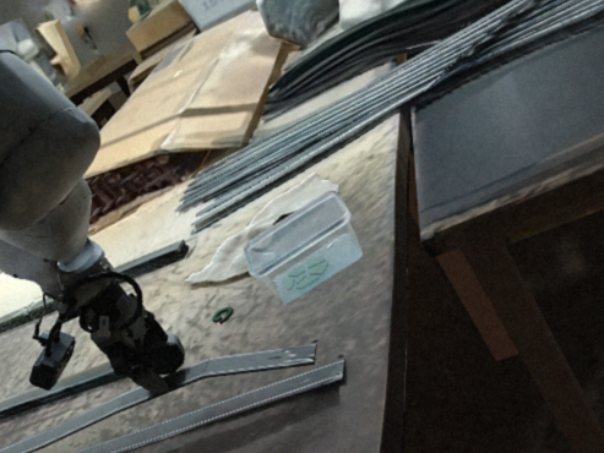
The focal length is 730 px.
From the camera's point of view, is the point at <593, 64> more than 2 metres away? True or false? Answer: False
Along the viewing direction, how far away is the clear plastic box @ <328, 252> in m? Reply in plain English. Answer: I'd estimate 1.053 metres.
How much distance separates the camera from the point at <512, 205> in m? Reply in plain English. Answer: That's 1.028 metres.
Distance from camera: which is greater, the point at <393, 266> or the point at <468, 169>? Reply in plain English. Answer: Farther: the point at <468, 169>
Estimate the true distance between the point at <196, 255> and the clear plastic box @ <328, 252>. Measure in m. Reply in plain English. Answer: Roughly 0.448 metres in a straight line.
What depth does the camera see the point at <145, 430> at in m? Reply in plain English. Answer: Maybe 0.996 metres.
